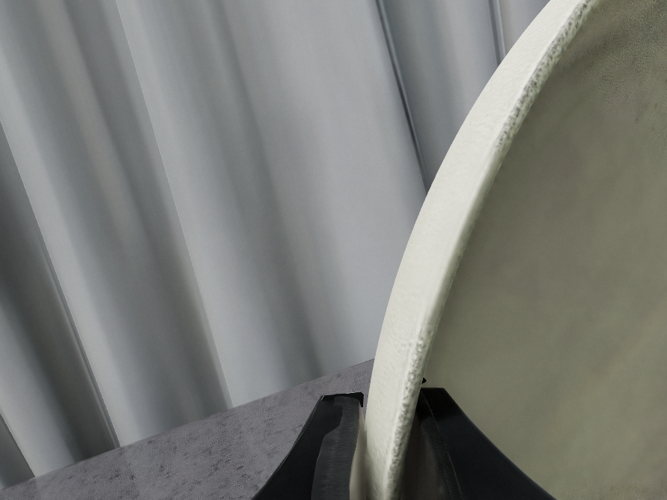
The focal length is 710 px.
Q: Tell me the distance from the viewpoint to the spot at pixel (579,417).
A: 17.8 centimetres
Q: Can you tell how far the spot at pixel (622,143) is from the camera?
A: 15.6 centimetres
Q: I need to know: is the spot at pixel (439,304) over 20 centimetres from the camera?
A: no
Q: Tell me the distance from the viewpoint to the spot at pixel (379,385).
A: 10.3 centimetres
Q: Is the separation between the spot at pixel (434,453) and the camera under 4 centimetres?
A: no
